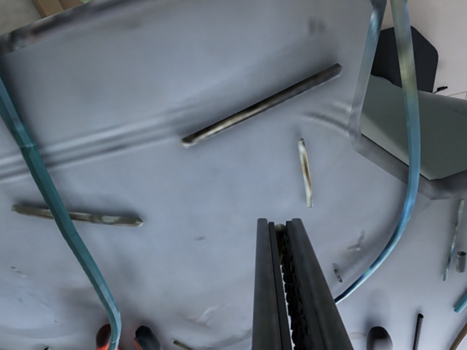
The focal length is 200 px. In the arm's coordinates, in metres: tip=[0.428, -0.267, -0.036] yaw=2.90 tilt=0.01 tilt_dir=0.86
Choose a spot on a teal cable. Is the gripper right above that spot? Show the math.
Teal cable: at (1, 90)
Going straight down, the gripper lands at: (271, 198)
Offset right in the image ~ -0.111 m
Offset up in the image ~ 0.057 m
Image right, in the arm's axes = (cos(yaw), sin(yaw)) = (cos(2.90), sin(2.90)) = (-0.971, 0.239)
Image up, in the arm's axes = (-sin(yaw), cos(yaw)) = (-0.239, -0.971)
Move = offset right * image right + offset up * image up = -0.111 * (-0.971, 0.239) + 0.057 * (-0.239, -0.971) = (0.094, -0.082) m
Target = tip + move = (0.428, -0.267) + (0.094, -0.082) = (0.522, -0.349) m
Distance to move = sqrt(0.094**2 + (-0.082)**2) = 0.125 m
Lined up (within 0.02 m)? 0.125 >= 0.02, so no
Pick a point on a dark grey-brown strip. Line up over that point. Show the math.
Dark grey-brown strip: at (291, 91)
Going straight down, the gripper lands at: (271, 198)
Offset right in the image ~ 0.006 m
Offset up in the image ~ 0.057 m
Image right, in the arm's axes = (cos(yaw), sin(yaw)) = (cos(2.90), sin(2.90)) = (-0.971, 0.239)
Image up, in the arm's axes = (-sin(yaw), cos(yaw)) = (-0.239, -0.971)
Move = offset right * image right + offset up * image up = 0.006 * (-0.971, 0.239) + 0.057 * (-0.239, -0.971) = (-0.019, -0.054) m
Target = tip + move = (0.428, -0.267) + (-0.019, -0.054) = (0.409, -0.321) m
Distance to move = sqrt((-0.019)**2 + (-0.054)**2) = 0.057 m
Lined up to begin with (within 0.02 m)? 0.057 >= 0.02, so no
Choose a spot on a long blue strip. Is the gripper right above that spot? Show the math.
Long blue strip: at (399, 23)
Going straight down, the gripper lands at: (271, 198)
Offset right in the image ~ 0.040 m
Offset up in the image ~ 0.079 m
Image right, in the arm's axes = (cos(yaw), sin(yaw)) = (cos(2.90), sin(2.90)) = (-0.971, 0.239)
Image up, in the arm's axes = (-sin(yaw), cos(yaw)) = (-0.239, -0.971)
Move = offset right * image right + offset up * image up = 0.040 * (-0.971, 0.239) + 0.079 * (-0.239, -0.971) = (-0.058, -0.067) m
Target = tip + move = (0.428, -0.267) + (-0.058, -0.067) = (0.370, -0.334) m
Distance to move = sqrt((-0.058)**2 + (-0.067)**2) = 0.089 m
Lined up (within 0.02 m)? 0.089 >= 0.02, so no
